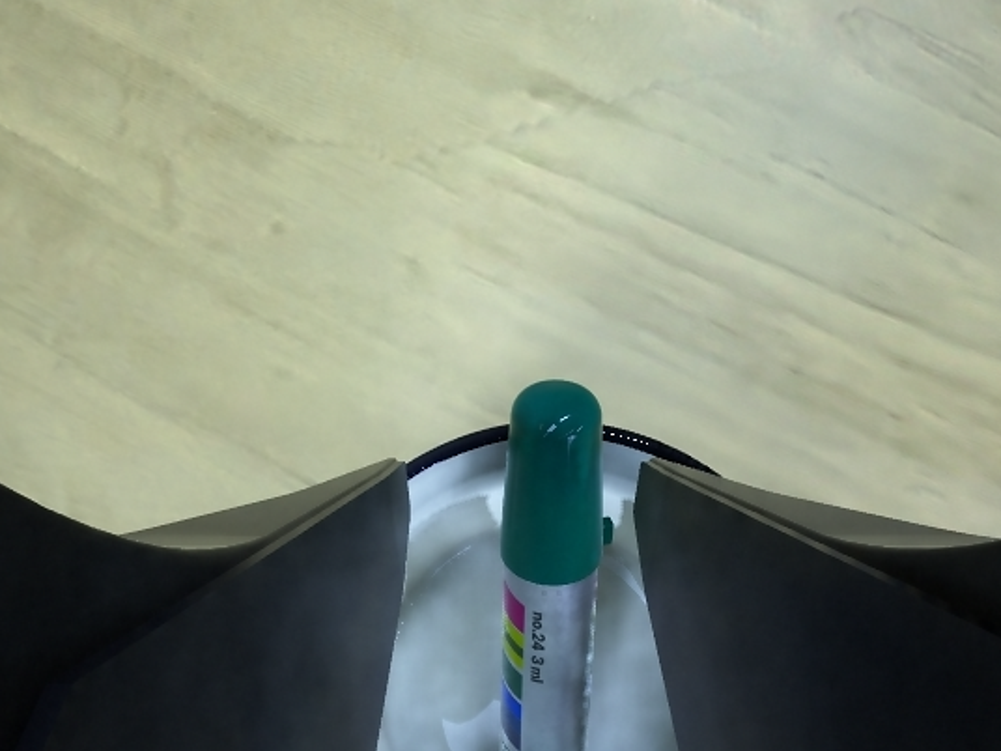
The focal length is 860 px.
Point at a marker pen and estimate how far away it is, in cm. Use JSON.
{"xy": [549, 733], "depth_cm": 16.8}
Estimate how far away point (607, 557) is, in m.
0.221
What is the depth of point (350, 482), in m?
0.091
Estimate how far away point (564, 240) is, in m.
0.258
